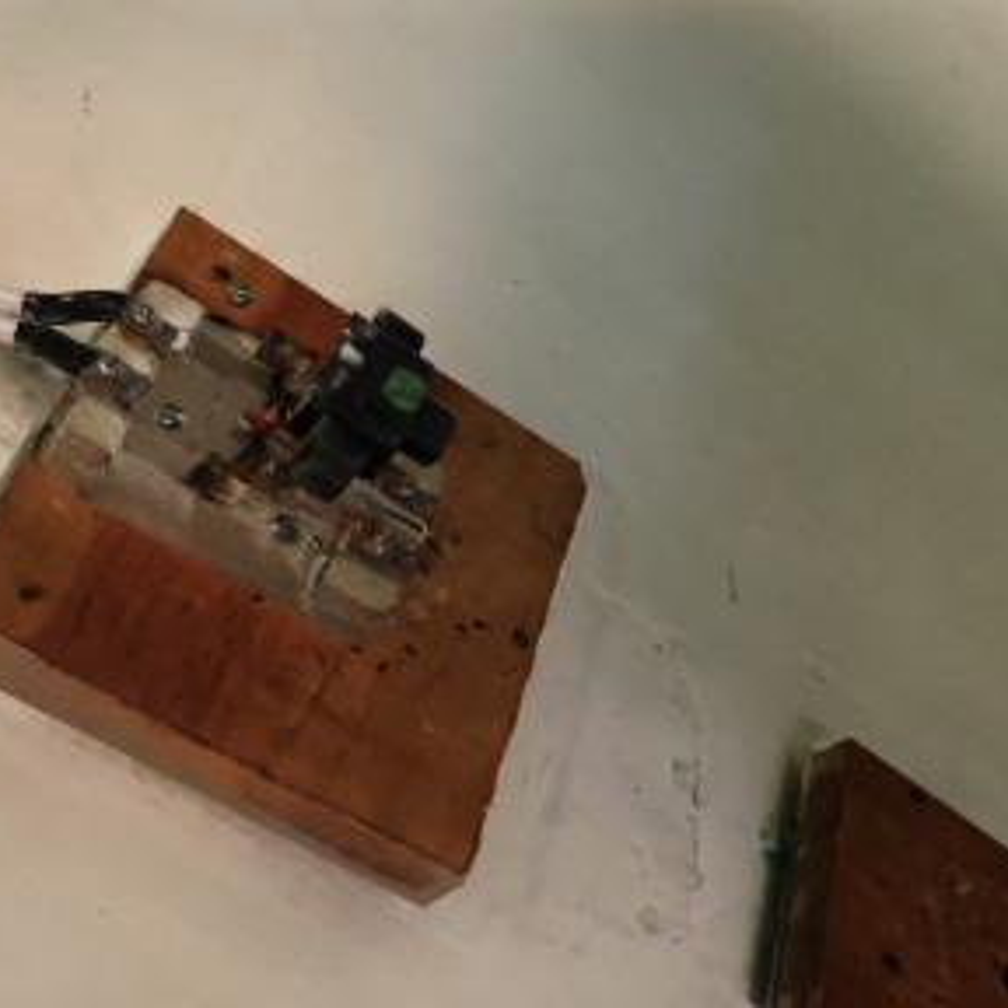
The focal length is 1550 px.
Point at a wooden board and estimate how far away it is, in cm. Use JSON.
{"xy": [383, 645], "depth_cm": 36.0}
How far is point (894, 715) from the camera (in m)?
0.488
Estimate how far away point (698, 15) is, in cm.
62.4
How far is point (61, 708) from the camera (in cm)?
32.3
